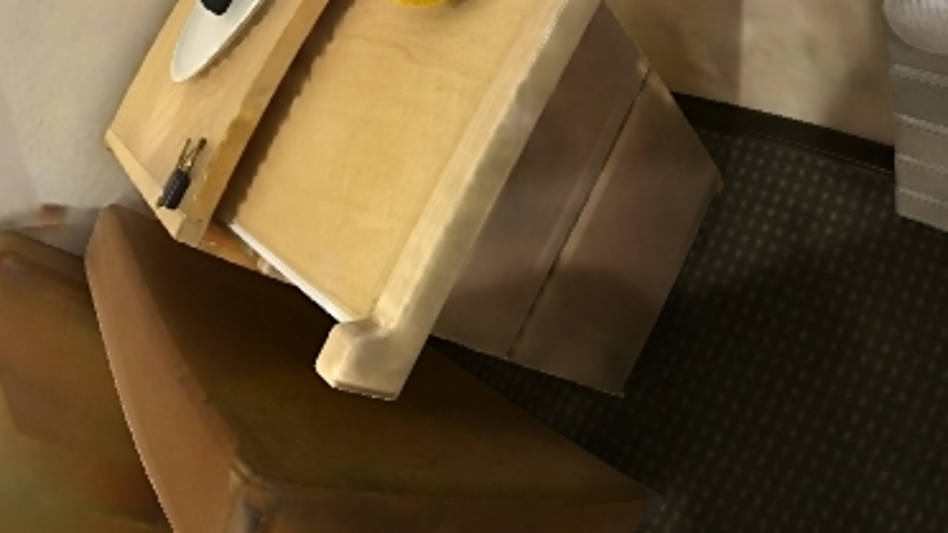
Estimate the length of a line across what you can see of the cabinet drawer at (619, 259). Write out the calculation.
True size ≈ 37.7 cm
Edge pixels: (562, 376), (687, 121)
Apparent size = sqrt((687 - 562)^2 + (376 - 121)^2) = 284 px
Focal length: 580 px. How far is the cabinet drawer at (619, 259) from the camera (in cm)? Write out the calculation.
Distance from the camera = focal length * true size / apparent size = 580 * 37.7 / 284 = 77.0 cm
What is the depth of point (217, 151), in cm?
36.2
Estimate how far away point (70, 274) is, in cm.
66.1
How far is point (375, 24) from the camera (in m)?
0.360
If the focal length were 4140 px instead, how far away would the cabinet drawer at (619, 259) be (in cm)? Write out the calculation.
Distance from the camera = focal length * true size / apparent size = 4140 * 37.7 / 284 = 549.6 cm
